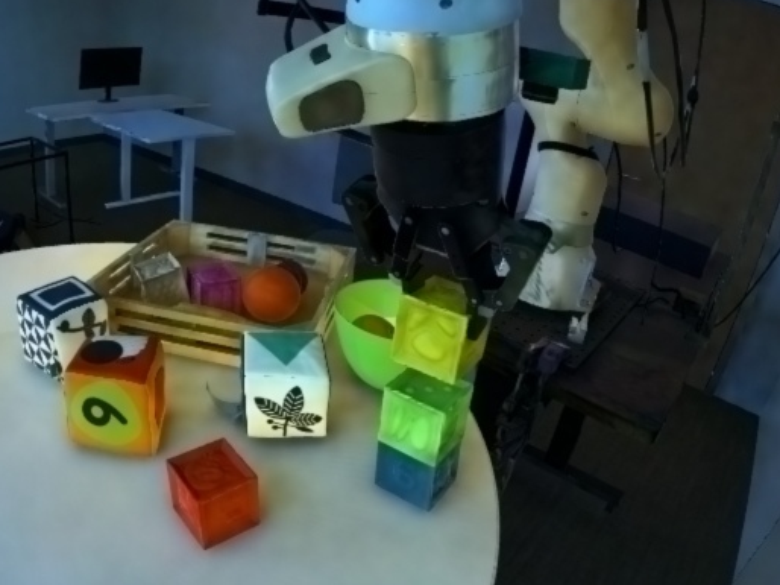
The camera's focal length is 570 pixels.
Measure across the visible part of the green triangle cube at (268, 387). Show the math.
Physical size ~ 9.8 cm
Edge pixels: (268, 331), (268, 437)
Size in the image = 437 - 331 = 106 px
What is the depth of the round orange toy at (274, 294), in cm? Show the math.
Physical size ~ 7.1 cm
Edge pixels: (242, 294), (300, 294)
Size in the image = 300 - 242 = 58 px
Distance from the camera = focal length * physical size / size in the image = 570 * 7.1 / 58 = 69.8 cm
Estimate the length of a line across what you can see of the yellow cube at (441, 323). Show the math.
Physical size ~ 7.4 cm
Edge pixels: (424, 373), (456, 282)
Size in the image = sqrt((456 - 424)**2 + (373 - 282)**2) = 96 px
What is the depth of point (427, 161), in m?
0.281
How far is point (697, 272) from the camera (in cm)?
136.9
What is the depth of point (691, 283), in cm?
132.8
